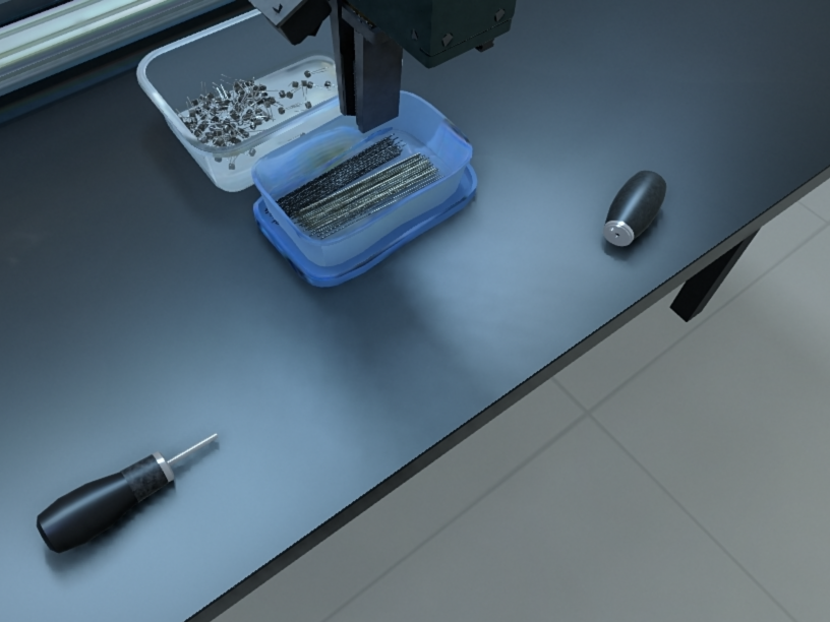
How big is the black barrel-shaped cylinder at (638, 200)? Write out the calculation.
Physical size ~ 5.2 cm
Edge pixels: (610, 241), (658, 174)
Apparent size = sqrt((658 - 610)**2 + (241 - 174)**2) = 82 px
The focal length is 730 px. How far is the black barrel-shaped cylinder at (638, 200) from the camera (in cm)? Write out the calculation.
Distance = focal length * physical size / apparent size = 730 * 5.2 / 82 = 46.3 cm
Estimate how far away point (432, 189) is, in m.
0.434
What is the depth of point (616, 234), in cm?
43.8
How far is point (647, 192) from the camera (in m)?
0.436
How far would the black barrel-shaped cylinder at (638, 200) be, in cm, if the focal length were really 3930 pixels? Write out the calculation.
Distance = focal length * physical size / apparent size = 3930 * 5.2 / 82 = 249.2 cm
